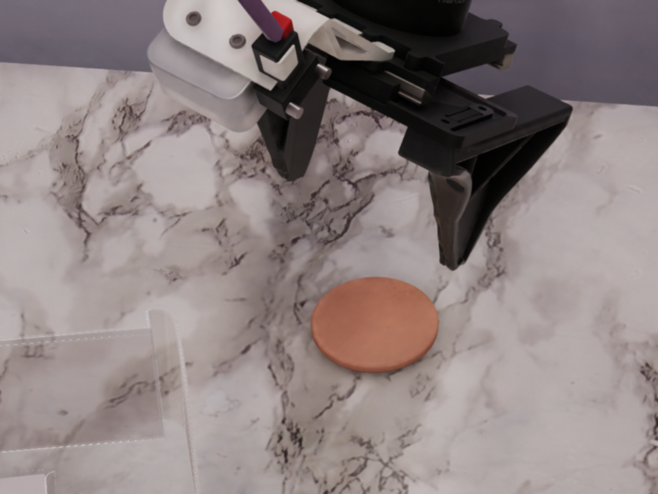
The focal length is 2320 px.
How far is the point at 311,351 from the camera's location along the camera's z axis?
0.994 meters

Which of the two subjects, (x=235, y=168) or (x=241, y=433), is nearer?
(x=241, y=433)

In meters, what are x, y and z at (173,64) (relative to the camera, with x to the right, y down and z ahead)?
(-0.054, -0.064, 0.816)

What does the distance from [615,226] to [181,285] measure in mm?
197

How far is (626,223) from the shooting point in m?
1.046

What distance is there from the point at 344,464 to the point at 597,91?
0.297m

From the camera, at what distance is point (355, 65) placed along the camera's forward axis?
2.782 feet

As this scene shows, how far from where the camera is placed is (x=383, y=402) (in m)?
0.971

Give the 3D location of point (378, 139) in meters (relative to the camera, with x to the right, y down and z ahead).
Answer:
(0.023, -0.051, 1.094)

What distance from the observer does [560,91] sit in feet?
3.813

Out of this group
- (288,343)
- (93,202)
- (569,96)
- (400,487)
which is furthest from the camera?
(569,96)

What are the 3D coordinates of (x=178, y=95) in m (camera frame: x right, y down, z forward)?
(-0.053, -0.054, 0.828)

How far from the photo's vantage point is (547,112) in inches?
35.47

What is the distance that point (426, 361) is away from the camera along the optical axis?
0.988 meters

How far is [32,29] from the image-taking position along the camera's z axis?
3.891 ft

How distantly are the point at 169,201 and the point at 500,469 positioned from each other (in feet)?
0.720

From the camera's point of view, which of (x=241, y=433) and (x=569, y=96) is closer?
(x=241, y=433)

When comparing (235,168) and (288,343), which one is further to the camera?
(235,168)

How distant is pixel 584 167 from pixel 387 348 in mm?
152

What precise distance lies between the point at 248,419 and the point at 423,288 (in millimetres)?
107

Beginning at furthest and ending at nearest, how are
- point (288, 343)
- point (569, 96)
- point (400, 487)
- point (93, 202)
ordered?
point (569, 96) → point (93, 202) → point (288, 343) → point (400, 487)

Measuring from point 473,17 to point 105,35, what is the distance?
1.057 ft

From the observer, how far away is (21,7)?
1177 millimetres
